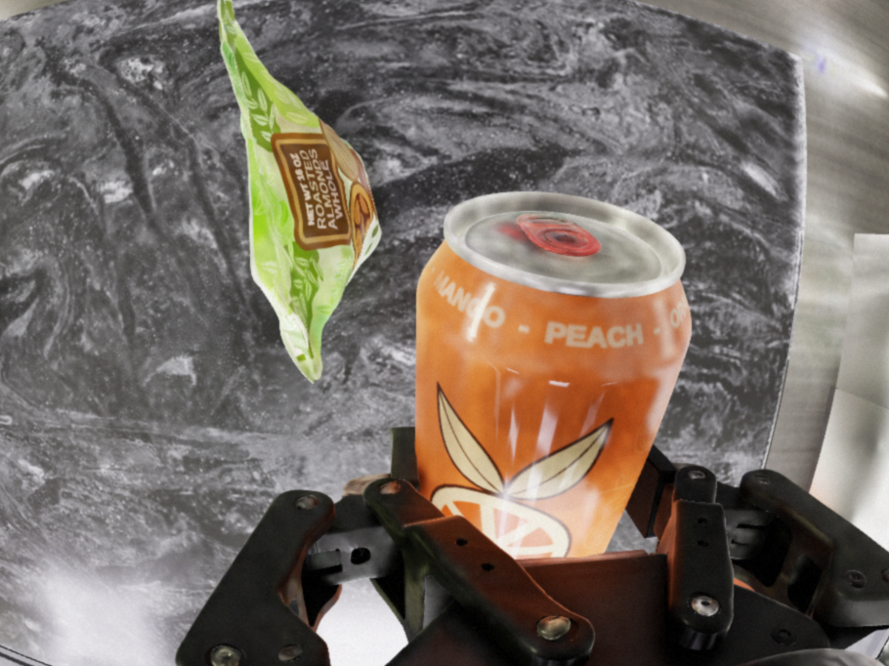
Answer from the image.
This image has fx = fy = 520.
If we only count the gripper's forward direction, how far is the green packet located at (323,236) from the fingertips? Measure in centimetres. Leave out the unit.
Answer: 9.1
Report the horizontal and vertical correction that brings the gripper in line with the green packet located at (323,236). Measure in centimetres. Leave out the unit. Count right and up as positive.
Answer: (-7.6, 6.5)
